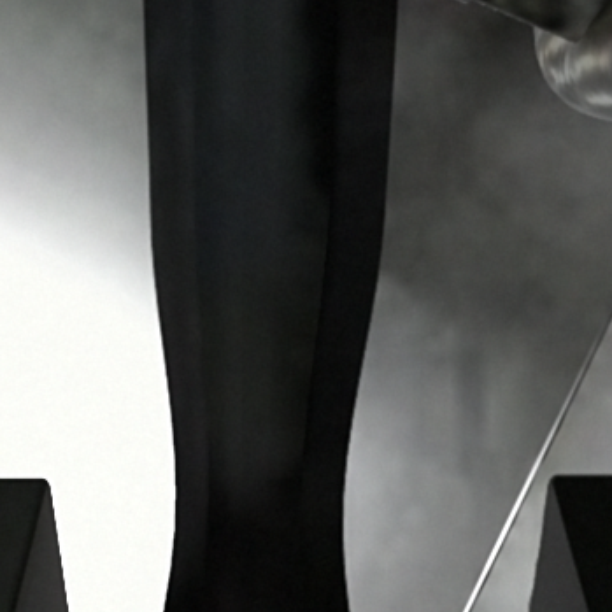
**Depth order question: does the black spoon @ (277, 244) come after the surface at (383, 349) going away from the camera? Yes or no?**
no

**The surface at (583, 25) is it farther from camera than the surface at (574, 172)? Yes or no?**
no

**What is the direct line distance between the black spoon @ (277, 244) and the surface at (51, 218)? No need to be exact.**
Around 4 inches, point to point.

